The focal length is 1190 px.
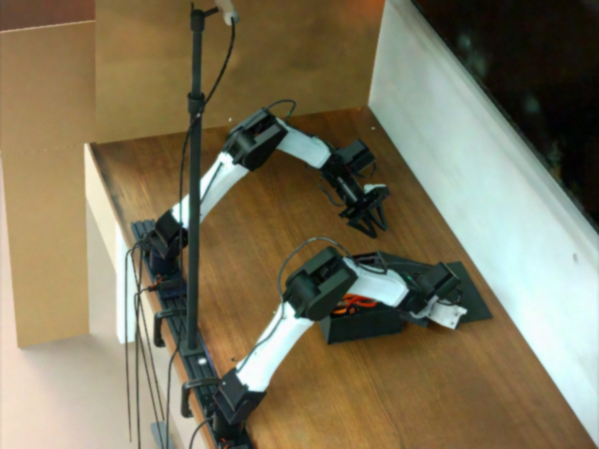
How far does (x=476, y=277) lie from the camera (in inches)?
116.83

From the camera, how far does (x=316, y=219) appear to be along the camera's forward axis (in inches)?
121.06

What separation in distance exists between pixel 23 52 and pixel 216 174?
0.639 metres

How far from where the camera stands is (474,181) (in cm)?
293.0

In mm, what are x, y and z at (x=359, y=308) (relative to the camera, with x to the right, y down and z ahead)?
(142, 197, 2811)

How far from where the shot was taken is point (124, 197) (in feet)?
10.059

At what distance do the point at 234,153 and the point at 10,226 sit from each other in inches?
35.66

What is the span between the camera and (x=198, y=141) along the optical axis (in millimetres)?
2261

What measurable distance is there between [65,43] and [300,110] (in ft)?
2.393

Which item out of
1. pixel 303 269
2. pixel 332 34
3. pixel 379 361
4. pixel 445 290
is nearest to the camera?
pixel 303 269

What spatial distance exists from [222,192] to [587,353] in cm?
88.4

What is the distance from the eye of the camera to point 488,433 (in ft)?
8.510

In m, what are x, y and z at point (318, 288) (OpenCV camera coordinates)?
(0.037, 0.123, 2.295)

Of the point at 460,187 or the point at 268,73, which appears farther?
the point at 268,73

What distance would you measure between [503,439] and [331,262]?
0.595 m

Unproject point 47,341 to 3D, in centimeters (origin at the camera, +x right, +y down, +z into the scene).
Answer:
(-77.2, 35.9, 365.6)

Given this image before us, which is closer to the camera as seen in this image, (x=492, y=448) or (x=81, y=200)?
(x=492, y=448)

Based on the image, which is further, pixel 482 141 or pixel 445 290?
pixel 482 141

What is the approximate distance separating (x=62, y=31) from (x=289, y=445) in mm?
1190

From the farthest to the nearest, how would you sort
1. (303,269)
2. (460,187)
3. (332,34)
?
(332,34)
(460,187)
(303,269)

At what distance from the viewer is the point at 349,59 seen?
10.970 feet

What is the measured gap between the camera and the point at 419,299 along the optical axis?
2.466 meters

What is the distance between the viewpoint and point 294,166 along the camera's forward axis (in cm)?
323.2
